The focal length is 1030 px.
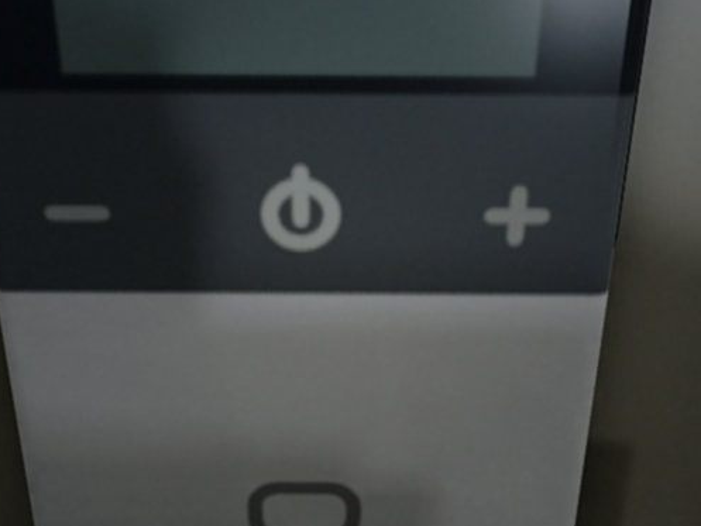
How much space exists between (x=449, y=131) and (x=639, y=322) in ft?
0.141

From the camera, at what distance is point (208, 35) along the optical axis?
82 millimetres

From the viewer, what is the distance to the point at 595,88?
84 mm

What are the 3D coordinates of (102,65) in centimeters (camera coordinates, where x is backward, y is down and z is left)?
(-8.3, -1.6, 2.0)

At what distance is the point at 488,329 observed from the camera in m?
0.094

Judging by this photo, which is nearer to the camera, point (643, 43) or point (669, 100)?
point (643, 43)

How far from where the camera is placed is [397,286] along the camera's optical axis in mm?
92

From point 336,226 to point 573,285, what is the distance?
0.022 metres

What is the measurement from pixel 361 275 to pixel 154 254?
18mm

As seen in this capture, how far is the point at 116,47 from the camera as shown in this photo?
82 mm

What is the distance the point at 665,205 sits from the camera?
0.110 m

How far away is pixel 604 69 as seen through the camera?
0.274 ft

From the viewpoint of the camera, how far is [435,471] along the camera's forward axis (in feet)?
0.332

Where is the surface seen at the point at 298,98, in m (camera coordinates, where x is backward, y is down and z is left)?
(-0.084, -0.013, 0.004)

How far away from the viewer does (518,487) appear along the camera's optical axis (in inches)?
4.02

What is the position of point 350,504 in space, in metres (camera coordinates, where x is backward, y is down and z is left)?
(-0.103, 0.024, 0.000)

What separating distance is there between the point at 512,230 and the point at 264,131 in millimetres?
23

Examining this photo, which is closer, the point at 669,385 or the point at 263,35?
the point at 263,35

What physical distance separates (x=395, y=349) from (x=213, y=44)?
0.105ft
